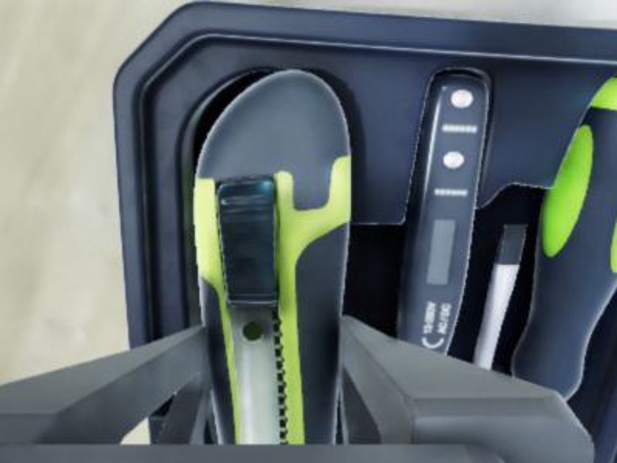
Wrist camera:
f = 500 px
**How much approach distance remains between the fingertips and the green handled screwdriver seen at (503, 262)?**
around 12 millimetres

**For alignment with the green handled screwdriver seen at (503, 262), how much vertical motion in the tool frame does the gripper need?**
18 millimetres up

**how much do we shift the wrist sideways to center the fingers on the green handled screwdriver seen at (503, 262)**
63 millimetres to the right

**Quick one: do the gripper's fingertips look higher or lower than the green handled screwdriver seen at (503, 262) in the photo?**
lower

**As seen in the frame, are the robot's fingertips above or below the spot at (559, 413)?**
above

